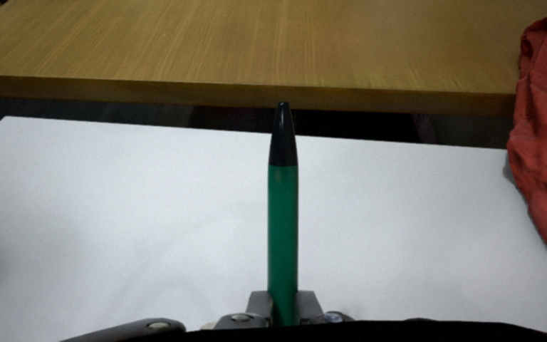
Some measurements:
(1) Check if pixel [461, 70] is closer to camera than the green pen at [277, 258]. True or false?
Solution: false
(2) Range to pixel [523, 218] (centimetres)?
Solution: 31.0 centimetres
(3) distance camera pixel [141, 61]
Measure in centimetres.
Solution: 46.9 centimetres
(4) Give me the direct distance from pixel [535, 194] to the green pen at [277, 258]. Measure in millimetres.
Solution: 251 millimetres
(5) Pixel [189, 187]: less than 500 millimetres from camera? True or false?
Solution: true
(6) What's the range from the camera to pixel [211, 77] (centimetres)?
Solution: 44.7 centimetres
